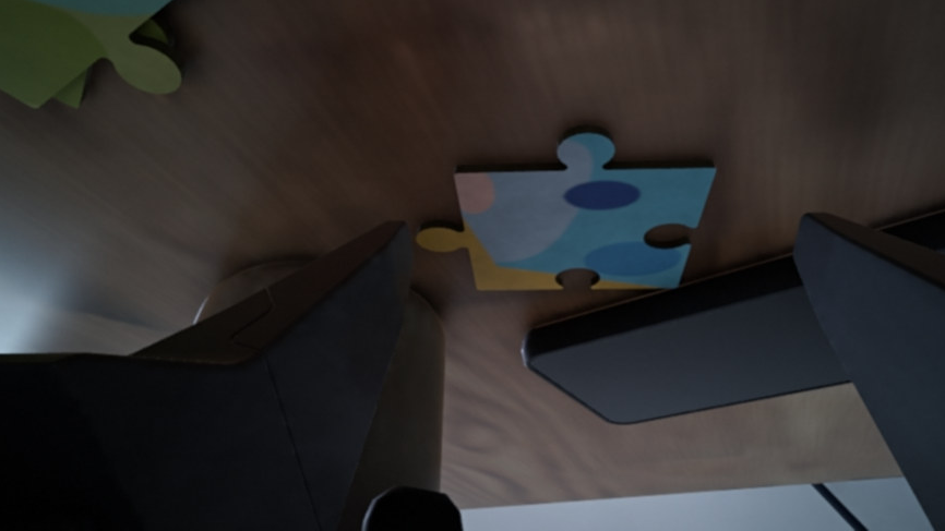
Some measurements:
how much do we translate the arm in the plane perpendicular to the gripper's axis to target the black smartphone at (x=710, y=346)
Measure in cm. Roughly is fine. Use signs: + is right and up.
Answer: [+4, -6]
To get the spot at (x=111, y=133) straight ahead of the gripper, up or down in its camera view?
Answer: up
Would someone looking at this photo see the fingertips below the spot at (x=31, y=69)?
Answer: yes
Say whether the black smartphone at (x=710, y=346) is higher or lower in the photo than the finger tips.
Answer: lower
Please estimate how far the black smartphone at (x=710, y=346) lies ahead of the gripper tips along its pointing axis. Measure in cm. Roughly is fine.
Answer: 4
